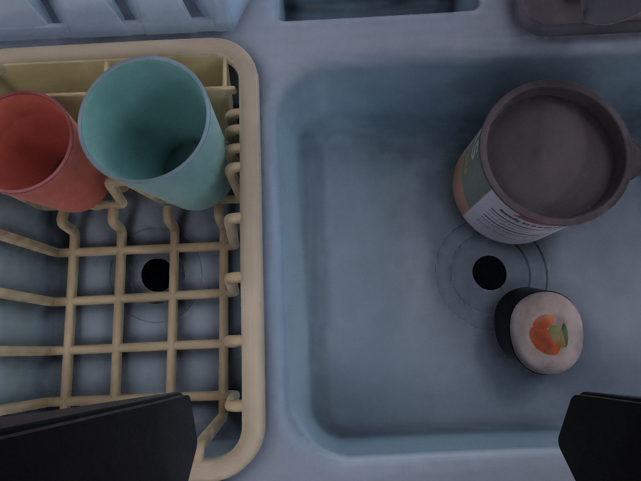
Do you know how far the fingertips are from the sushi roll located at (x=556, y=342)? Approx. 17.2 centimeters
On which side, left or right, of the fingers is the green cup located at (x=142, y=124)? Left
Determine the left-right offset of the yellow dish rack located at (x=51, y=72) from the fingertips. 13.4 centimeters left
